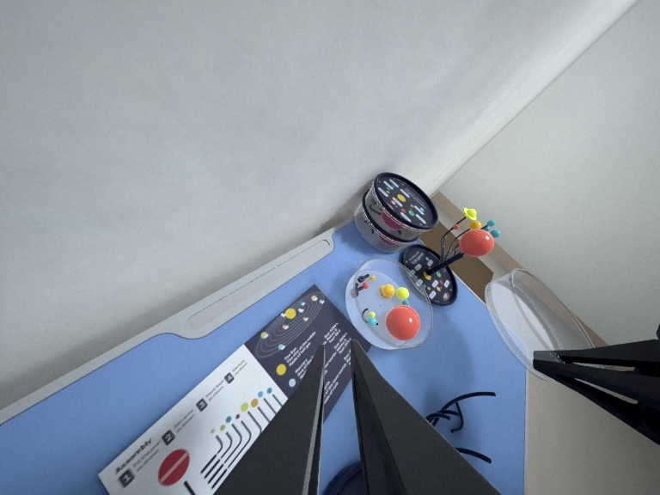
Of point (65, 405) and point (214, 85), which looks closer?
point (214, 85)

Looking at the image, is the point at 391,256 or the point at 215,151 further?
the point at 391,256

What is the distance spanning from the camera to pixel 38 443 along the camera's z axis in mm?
125

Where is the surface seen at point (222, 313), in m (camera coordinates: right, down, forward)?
(-0.113, 0.069, 0.206)

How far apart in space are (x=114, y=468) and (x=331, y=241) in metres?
0.283

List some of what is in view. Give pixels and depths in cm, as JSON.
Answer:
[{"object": "red planet ball", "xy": [401, 321], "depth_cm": 23.9}, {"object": "clear round container", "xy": [540, 330], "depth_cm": 26.0}, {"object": "solar system model", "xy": [420, 260], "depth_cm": 37.9}]

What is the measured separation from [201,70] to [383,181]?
295 millimetres

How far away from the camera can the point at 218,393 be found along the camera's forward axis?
0.553 feet

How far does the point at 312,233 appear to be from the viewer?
13.81 inches

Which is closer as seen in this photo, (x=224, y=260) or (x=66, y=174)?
(x=66, y=174)

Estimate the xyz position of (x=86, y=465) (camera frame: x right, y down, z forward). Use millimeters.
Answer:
(-158, 141, 127)

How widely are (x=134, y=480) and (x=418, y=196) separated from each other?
17.55 inches

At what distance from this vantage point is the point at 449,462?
0.043 metres

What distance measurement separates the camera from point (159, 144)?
0.093 meters

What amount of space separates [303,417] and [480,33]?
1.195 ft

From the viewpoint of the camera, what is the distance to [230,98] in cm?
9.8

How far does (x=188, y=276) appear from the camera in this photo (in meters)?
0.193

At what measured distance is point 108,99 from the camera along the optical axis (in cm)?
7.2
